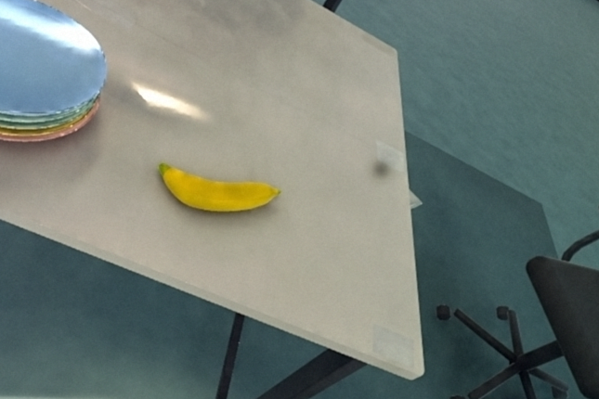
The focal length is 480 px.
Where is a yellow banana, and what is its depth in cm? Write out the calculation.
Location: (246, 193)
Endpoints: (165, 182), (266, 203)
Apparent span = sqrt((266 - 165)^2 + (203 - 182)^2) = 103 px
Actual span: about 13.0 cm
Depth = focal length * actual span / apparent span = 480 * 13.0 / 103 = 60.6 cm
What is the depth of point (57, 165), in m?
0.530
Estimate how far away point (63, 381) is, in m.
1.126
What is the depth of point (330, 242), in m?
0.652
